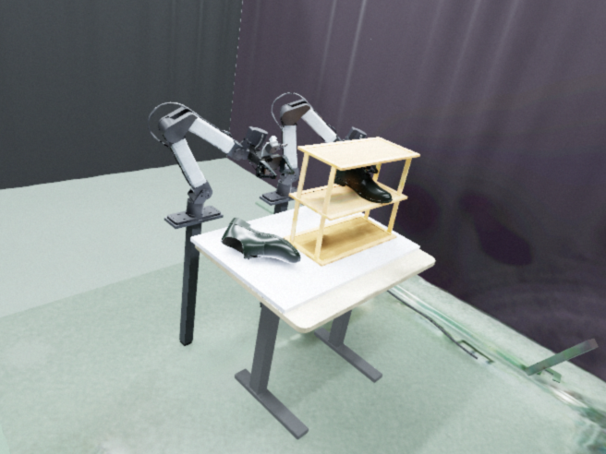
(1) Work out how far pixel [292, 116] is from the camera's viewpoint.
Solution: 2.01 m.
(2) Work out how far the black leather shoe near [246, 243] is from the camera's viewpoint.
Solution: 1.71 m.
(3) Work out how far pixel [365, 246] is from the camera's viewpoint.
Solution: 1.95 m.
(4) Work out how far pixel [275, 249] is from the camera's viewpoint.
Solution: 1.71 m.
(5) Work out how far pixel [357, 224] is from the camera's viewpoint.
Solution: 2.12 m.
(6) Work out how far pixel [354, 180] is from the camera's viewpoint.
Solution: 1.92 m.
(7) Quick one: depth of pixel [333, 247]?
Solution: 1.91 m.
